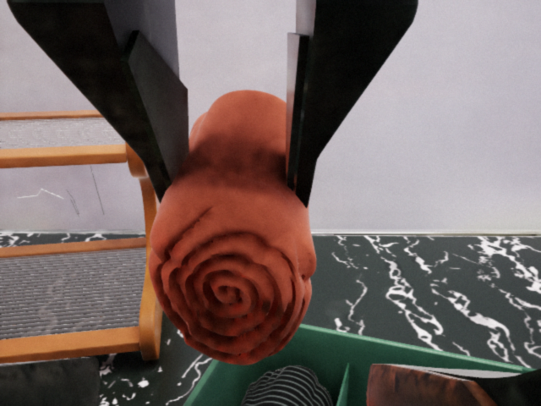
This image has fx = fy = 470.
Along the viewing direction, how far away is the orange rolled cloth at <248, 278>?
116 mm
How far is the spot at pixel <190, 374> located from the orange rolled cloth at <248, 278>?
267 mm
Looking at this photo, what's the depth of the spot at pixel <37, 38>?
101 mm
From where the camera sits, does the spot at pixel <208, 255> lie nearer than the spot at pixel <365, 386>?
yes
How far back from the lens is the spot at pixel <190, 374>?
353 mm
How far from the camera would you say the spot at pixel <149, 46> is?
116 mm
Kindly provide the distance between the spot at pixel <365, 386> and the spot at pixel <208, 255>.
188 mm
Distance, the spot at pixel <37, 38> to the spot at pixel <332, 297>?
388 mm
